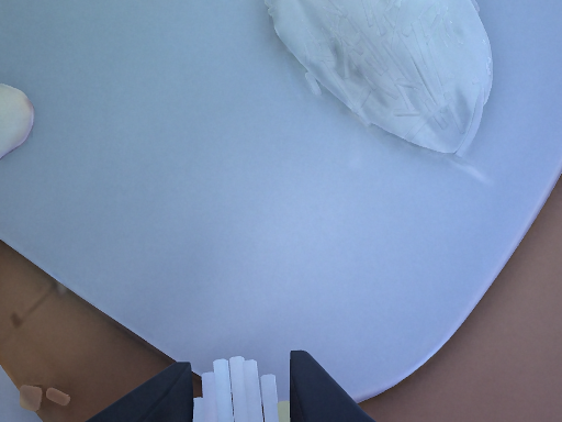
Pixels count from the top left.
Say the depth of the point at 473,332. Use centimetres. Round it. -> 13 centimetres
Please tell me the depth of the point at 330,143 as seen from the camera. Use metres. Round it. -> 0.15 metres
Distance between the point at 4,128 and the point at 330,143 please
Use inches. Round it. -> 4 inches
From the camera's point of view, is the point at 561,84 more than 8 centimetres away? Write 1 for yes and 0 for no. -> 1
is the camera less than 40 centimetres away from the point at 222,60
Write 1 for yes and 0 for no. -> 1
